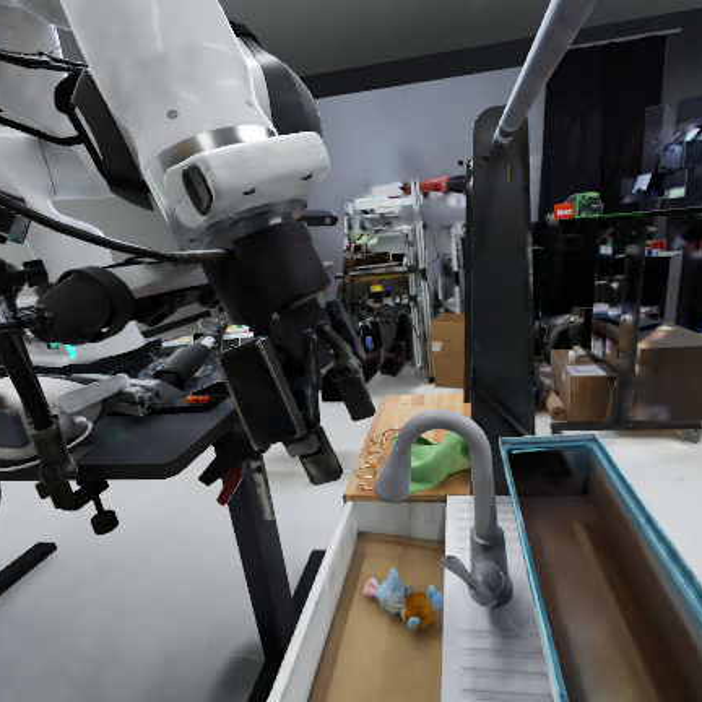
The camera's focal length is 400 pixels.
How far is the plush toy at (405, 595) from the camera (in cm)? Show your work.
True span ≈ 7.3 cm
Opposite edges: (386, 580), (433, 617)
Span in the image = √((433 − 386)² + (617 − 580)²) = 60 px
Distance = focal length × true span / span in the image = 400 × 7.3 / 60 = 48.7 cm
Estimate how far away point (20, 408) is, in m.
0.483
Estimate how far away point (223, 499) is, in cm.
66.9
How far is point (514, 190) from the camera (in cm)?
48.2
